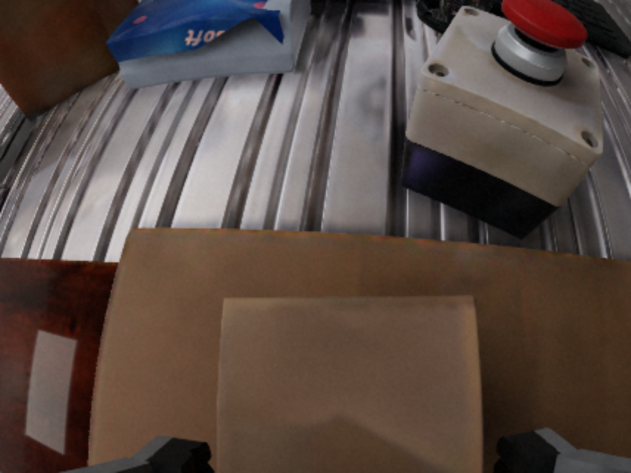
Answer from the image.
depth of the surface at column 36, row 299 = 16.6 centimetres
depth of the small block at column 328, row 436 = 6.3 centimetres
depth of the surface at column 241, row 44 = 20.0 centimetres
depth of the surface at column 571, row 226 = 15.1 centimetres
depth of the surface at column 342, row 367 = 6.9 centimetres
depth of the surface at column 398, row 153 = 19.3 centimetres
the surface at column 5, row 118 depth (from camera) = 27.9 centimetres
